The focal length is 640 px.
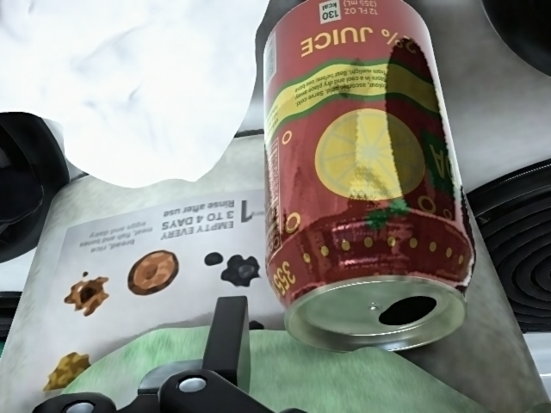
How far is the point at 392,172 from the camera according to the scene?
0.603 ft

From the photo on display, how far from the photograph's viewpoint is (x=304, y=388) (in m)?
0.207

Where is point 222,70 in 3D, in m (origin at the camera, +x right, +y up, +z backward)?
(-0.018, 0.047, -0.219)

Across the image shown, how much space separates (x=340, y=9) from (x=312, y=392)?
13.1 centimetres

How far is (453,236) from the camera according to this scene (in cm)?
18.2

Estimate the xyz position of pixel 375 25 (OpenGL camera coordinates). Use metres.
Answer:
(0.034, 0.062, -0.218)

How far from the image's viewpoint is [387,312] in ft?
0.734

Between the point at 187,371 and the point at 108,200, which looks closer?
the point at 187,371

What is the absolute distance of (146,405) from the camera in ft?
0.382

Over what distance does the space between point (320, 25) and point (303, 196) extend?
0.069 m

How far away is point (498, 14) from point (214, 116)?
11.5cm

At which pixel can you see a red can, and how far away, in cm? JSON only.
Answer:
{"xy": [356, 103], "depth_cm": 19.8}

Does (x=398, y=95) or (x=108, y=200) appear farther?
(x=108, y=200)

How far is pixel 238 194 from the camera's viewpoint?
0.902ft

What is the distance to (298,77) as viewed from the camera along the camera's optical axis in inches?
8.46

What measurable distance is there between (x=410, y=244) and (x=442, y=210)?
0.016 m

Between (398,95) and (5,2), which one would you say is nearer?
(398,95)

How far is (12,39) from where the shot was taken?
0.774ft
